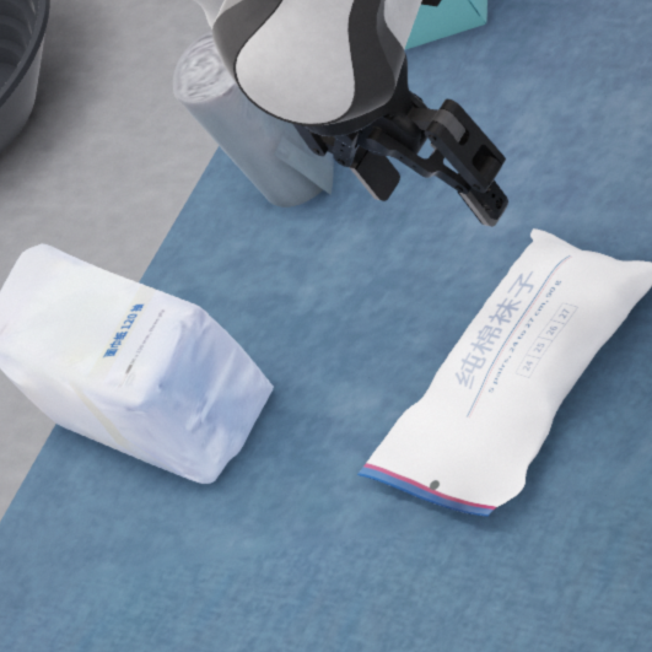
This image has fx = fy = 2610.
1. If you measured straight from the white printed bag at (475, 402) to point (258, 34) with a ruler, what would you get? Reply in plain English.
The 3D distance between the white printed bag at (475, 402) and point (258, 34) comes to 1.4 ft.
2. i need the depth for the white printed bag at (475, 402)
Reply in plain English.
The range from the camera to the white printed bag at (475, 402) is 5.6 ft.
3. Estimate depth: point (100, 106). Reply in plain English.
Relative to the camera, point (100, 106) sits at a depth of 11.2 ft.
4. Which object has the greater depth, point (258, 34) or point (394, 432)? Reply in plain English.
Given point (258, 34) and point (394, 432), the farther one from the lens is point (394, 432).
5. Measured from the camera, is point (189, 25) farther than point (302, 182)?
yes
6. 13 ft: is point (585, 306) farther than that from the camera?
no
